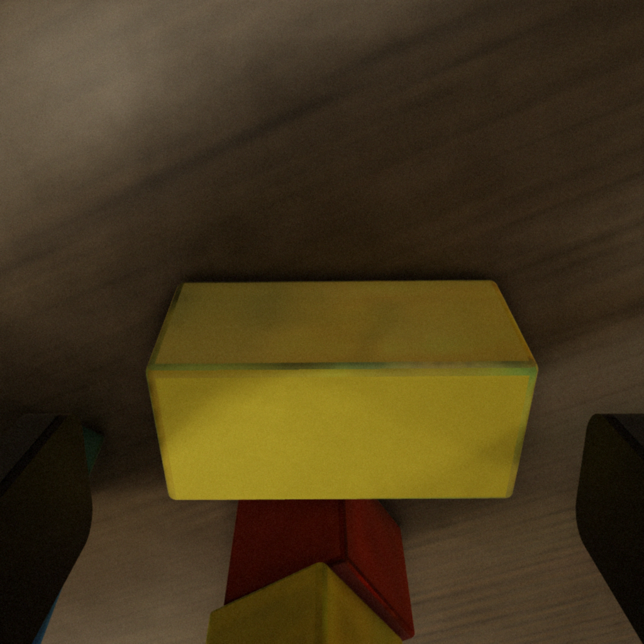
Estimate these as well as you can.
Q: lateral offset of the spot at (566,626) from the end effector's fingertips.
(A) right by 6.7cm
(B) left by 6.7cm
(A) right by 6.7cm
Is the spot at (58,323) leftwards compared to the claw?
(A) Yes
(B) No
(A) Yes
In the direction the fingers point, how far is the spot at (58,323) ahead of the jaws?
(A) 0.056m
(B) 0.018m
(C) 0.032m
(C) 0.032m
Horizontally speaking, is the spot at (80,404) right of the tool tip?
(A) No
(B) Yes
(A) No
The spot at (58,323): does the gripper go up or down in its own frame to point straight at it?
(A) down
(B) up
(B) up
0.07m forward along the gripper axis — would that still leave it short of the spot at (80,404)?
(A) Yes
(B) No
(B) No
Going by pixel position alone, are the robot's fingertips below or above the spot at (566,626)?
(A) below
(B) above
(B) above
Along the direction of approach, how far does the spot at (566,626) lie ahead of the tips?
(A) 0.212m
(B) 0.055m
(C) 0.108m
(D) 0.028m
(B) 0.055m
